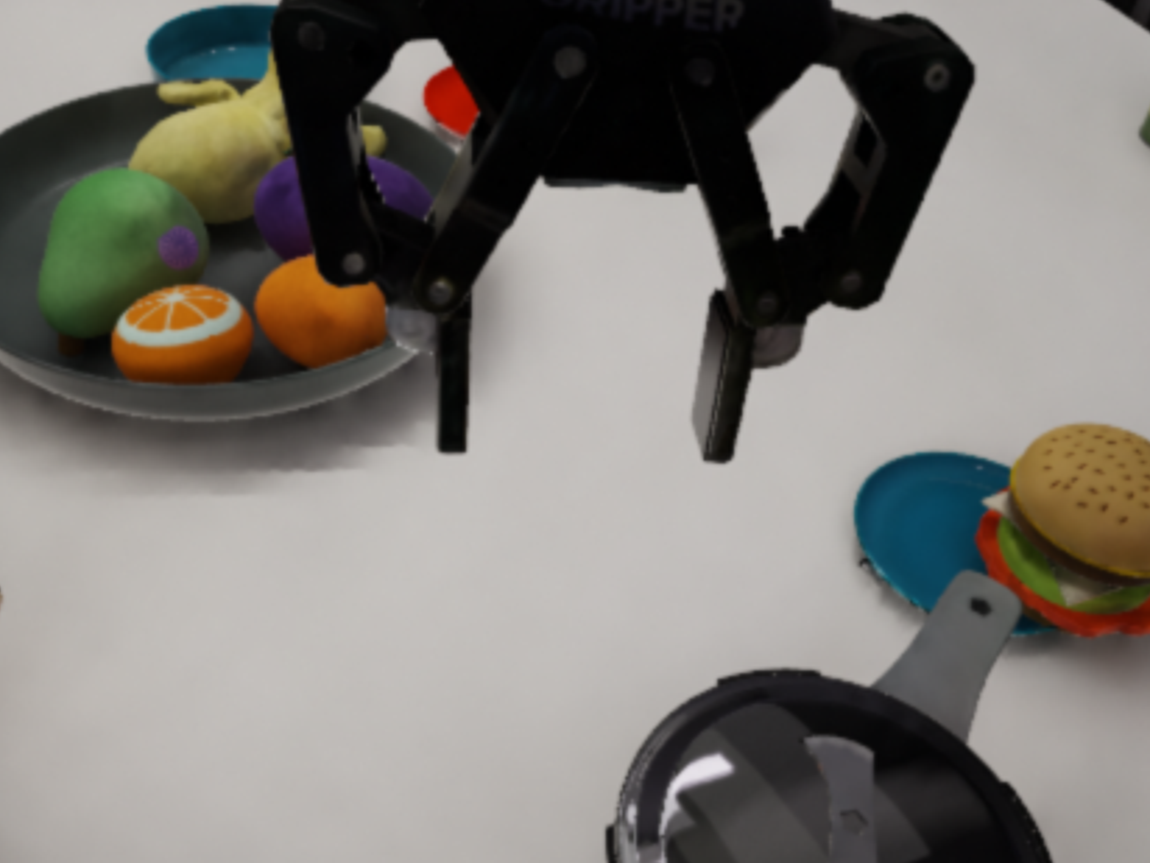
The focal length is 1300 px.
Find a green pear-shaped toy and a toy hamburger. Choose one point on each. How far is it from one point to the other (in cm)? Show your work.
Green pear-shaped toy: pixel (146, 249), depth ≈ 55.3 cm
Toy hamburger: pixel (1117, 492), depth ≈ 46.6 cm
Offset in the image plane ≈ 39.0 cm
Depth offset = 55.3 - 46.6 = 8.7 cm
Straight-line distance = √(offset in the image plane² + depth offset²) = √(39.0² + 8.7²) = 40.0 cm
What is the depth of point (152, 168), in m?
0.598
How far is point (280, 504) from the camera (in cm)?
52.0
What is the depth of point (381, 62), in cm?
25.1
